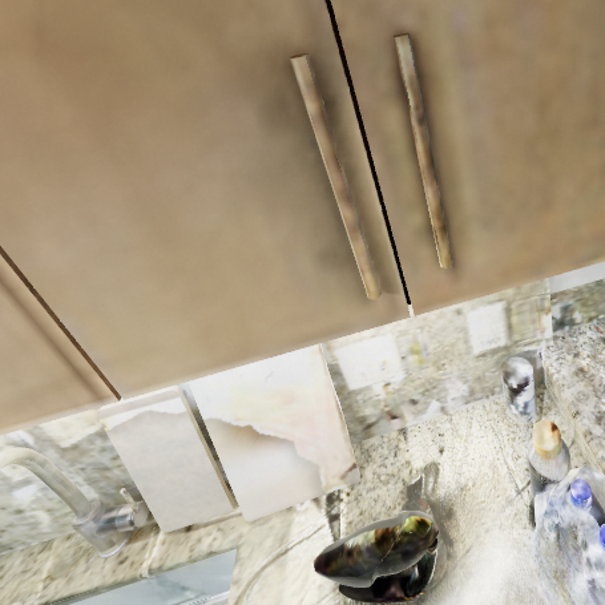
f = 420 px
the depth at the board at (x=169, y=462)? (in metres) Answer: Approximately 1.001 m.
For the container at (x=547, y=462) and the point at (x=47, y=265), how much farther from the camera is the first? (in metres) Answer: Approximately 0.244 m.
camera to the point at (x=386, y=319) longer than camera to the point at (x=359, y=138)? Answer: Yes.
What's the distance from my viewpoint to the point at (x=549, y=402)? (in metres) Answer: Approximately 0.891 m.
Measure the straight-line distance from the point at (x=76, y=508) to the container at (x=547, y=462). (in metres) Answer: Approximately 0.839 m.
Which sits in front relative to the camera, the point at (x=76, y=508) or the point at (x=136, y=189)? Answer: The point at (x=136, y=189).
